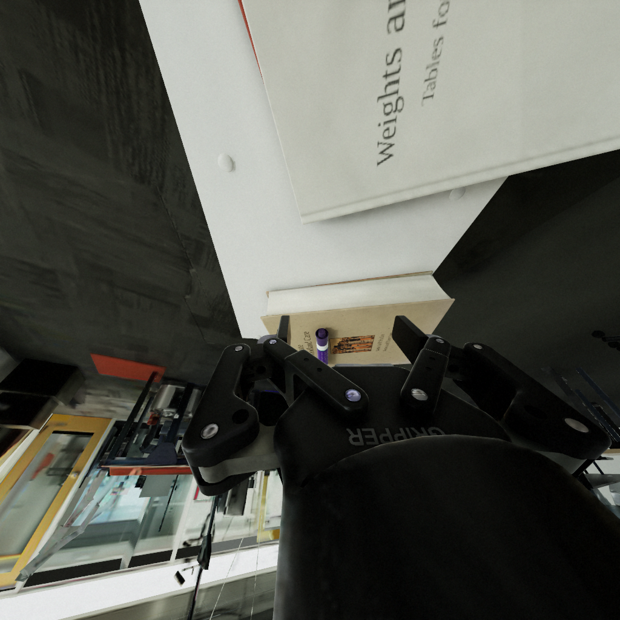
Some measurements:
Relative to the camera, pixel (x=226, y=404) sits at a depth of 73 millimeters.
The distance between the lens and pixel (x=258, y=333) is 390 millimeters.
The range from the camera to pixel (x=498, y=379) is 92 millimeters.
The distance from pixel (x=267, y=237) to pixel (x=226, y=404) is 197 millimeters.
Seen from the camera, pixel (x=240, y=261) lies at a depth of 254 millimeters.
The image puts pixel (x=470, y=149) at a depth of 131 millimeters.
